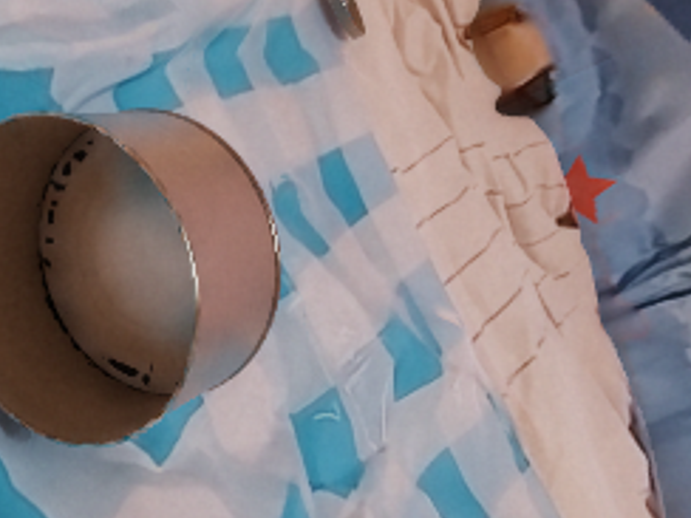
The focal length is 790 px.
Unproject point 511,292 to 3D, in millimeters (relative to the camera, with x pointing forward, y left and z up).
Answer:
(807, -158, -35)

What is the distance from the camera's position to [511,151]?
96.1 centimetres

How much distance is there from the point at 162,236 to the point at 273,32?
319 mm

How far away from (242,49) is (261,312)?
0.28 metres

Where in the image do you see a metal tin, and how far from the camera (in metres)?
(103, 222), 0.268 metres

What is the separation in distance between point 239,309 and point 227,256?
18 mm

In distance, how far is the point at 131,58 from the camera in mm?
340

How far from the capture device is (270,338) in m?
0.40

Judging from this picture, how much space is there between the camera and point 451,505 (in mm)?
528

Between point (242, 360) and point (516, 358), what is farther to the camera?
point (516, 358)

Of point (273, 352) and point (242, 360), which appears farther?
point (273, 352)

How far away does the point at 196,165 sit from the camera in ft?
0.73

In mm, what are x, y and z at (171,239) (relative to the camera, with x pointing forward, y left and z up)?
(258, 59, 7)

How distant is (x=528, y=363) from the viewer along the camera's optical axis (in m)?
0.76

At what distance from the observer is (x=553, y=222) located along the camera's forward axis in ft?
3.33

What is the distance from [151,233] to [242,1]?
8.48 inches

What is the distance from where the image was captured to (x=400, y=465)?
48.6 cm

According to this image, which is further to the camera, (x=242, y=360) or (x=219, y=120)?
(x=219, y=120)
